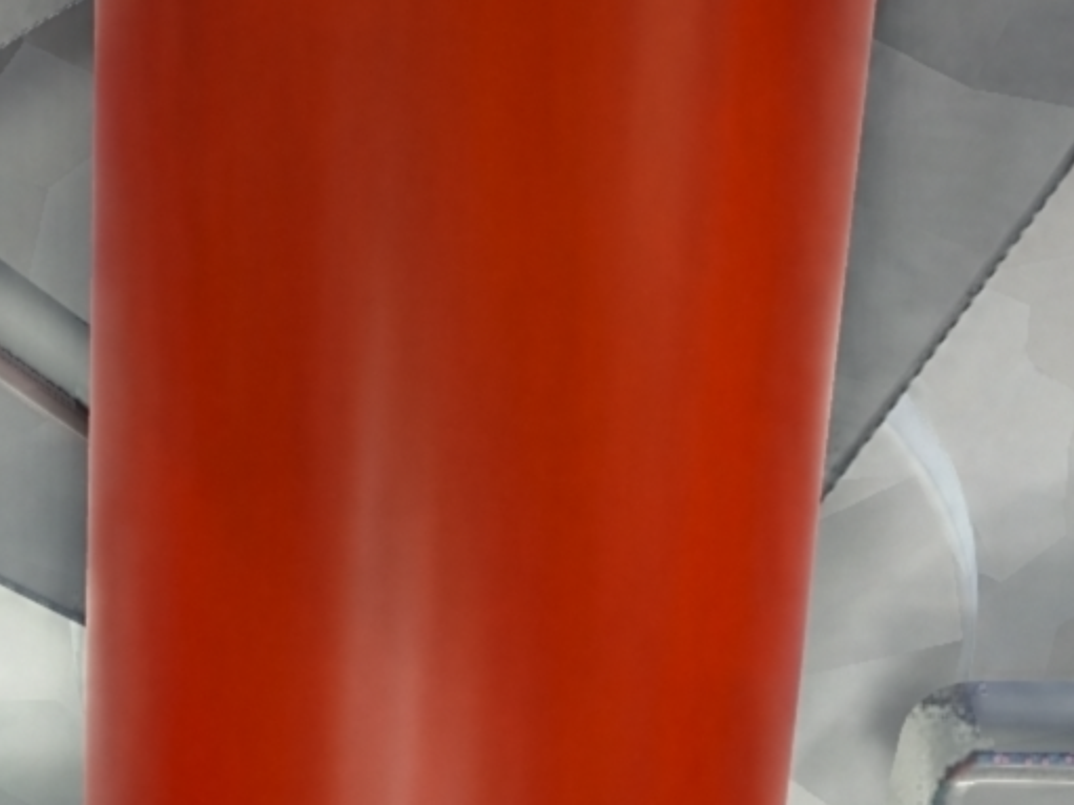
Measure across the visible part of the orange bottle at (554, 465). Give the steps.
True size ≈ 3.3 cm
Opposite edges: (88, 458), (823, 470)
Apparent size = sqrt((823 - 88)^2 + (470 - 458)^2) = 735 px
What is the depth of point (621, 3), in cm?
11.1
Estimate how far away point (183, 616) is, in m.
0.127
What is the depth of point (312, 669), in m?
0.124
